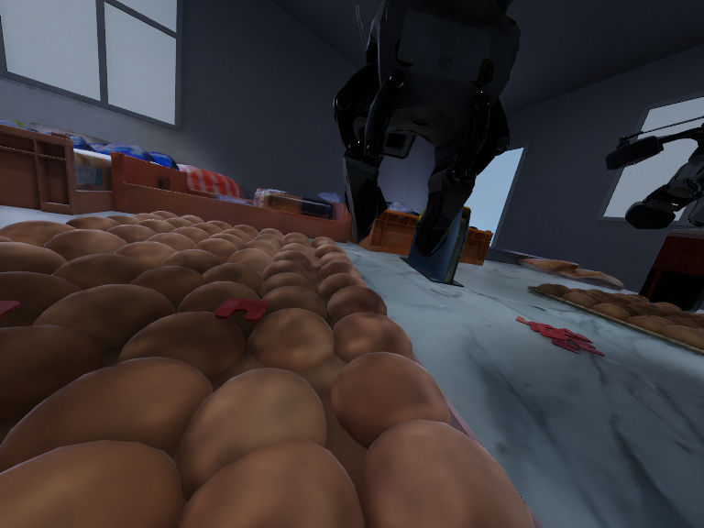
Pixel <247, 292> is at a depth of 14.8cm.
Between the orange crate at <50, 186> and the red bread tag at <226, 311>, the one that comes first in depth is the red bread tag.
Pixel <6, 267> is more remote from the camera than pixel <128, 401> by 6.3cm.
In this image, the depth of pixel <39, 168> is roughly 34.5cm.
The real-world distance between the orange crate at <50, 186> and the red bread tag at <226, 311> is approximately 50.9cm.
